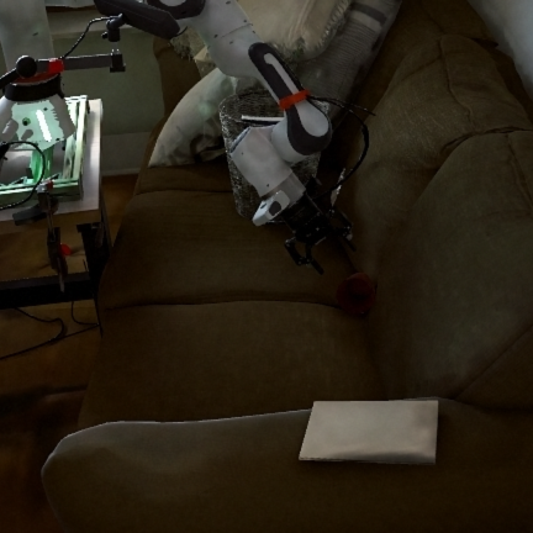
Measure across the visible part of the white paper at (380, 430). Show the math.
True size ≈ 17.8 cm
Edges: (307, 428), (436, 433)
Size in the image = √((436 − 307)² + (433 − 428)²) = 129 px
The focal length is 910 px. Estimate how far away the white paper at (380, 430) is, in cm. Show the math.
Distance from the camera = focal length × true size ÷ size in the image = 910 × 17.8 ÷ 129 = 125.6 cm
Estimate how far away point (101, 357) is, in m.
1.886
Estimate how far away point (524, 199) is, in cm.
150.8
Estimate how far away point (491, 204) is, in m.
1.529
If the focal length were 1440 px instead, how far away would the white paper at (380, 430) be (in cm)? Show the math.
Distance from the camera = focal length × true size ÷ size in the image = 1440 × 17.8 ÷ 129 = 198.7 cm
